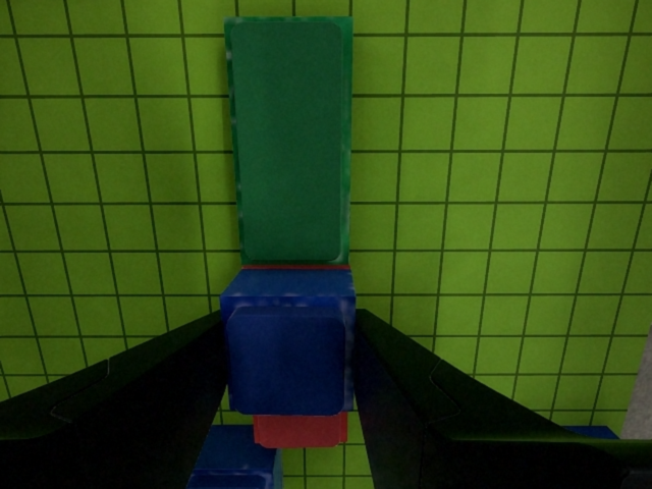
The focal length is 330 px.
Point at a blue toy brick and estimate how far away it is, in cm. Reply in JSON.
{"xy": [285, 333], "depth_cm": 7.3}
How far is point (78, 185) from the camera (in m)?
0.105
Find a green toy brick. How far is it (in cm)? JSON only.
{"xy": [292, 167], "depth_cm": 8.4}
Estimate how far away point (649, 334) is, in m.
0.127
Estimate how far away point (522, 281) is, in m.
0.113
